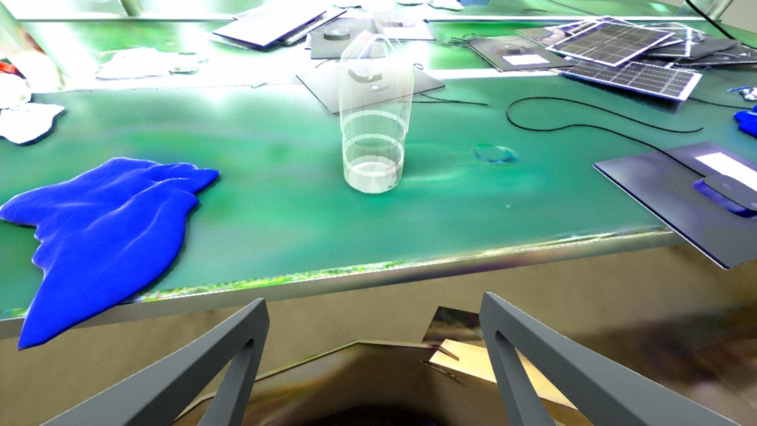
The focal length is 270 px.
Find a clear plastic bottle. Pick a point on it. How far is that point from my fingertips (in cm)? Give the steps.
Where the fingertips would meet: at (374, 307), depth ≈ 11.3 cm
Clear plastic bottle: at (372, 59), depth ≈ 21.2 cm
Forward = object depth − fingertip depth = 21.2 − 11.3 = 9.9 cm
Right of the fingertips ≈ -0.3 cm
Down from the fingertips ≈ -15.9 cm
Distance = √(forward² + right² + down²) = √(9.9² + (-0.3)² + (-15.9)²) = 18.7 cm
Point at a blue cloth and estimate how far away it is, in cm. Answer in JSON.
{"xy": [93, 239], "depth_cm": 23.1}
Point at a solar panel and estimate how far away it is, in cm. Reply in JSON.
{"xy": [723, 229], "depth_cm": 29.4}
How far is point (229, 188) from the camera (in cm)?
30.9
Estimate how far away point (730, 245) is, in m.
0.28
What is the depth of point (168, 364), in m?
0.07
